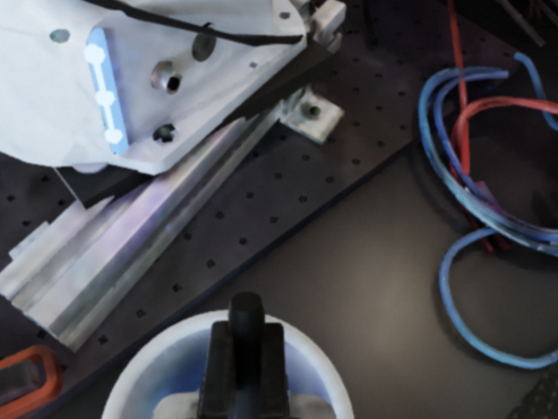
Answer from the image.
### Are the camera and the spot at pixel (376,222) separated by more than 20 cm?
yes

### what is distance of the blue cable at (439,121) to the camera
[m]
0.359

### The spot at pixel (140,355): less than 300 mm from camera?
yes

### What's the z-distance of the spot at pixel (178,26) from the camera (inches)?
10.1

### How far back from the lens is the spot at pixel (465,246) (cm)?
33.5

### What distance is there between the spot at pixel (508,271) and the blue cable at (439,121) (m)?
0.113

